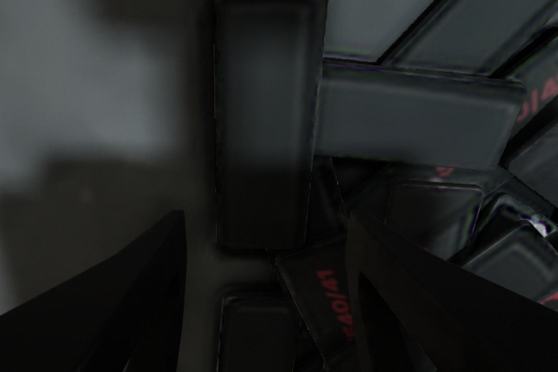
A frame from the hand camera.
> If I wanted my jaws lined up with the surface at (450,155), how far would I slide sideways? Answer in cm.
right 4.5 cm
> Distance, please: fingertips to the black label @ (265,203). Answer in cm.
approx. 1.1 cm
> What's the left-right separation from the fingertips to the surface at (399,28)? Answer in cm.
right 3.0 cm
> How far are the tips of the gripper jaws from the surface at (496,170)? Answer in cm.
approx. 6.0 cm
